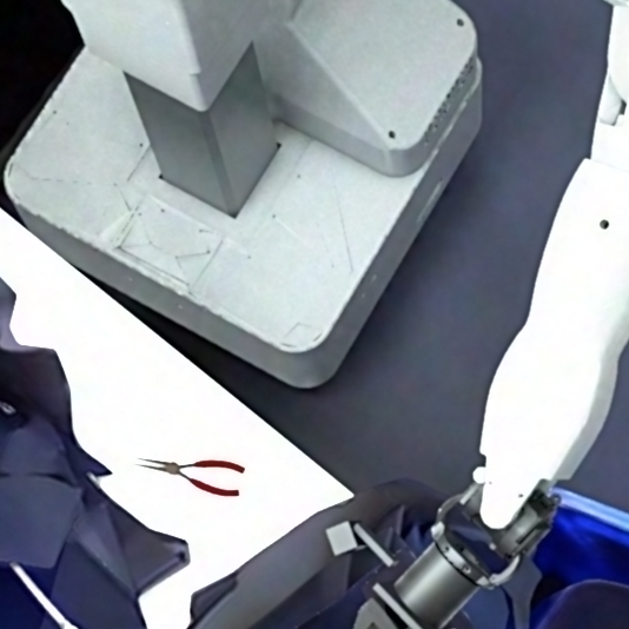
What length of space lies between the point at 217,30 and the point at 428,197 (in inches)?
30.04

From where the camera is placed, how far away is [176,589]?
236.4cm

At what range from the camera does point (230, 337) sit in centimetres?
318.4

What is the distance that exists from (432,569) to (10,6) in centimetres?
150.4

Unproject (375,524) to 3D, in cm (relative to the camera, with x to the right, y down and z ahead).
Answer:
(6.1, 21.0, 234.6)

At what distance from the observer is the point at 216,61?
2626mm

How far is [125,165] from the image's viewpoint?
3.161 metres

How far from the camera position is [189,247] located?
10.240 ft

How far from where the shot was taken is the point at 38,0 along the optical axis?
331.6 centimetres

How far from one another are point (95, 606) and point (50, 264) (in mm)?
368

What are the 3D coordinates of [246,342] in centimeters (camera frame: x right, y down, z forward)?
(-9.1, 3.7, 315.2)

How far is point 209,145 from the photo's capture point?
2.876 meters

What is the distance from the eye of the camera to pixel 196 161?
297.3 centimetres

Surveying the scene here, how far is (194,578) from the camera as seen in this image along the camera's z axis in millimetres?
2366

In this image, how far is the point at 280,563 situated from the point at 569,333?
472mm

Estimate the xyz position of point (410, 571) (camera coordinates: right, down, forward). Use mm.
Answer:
(86, 229, 2093)
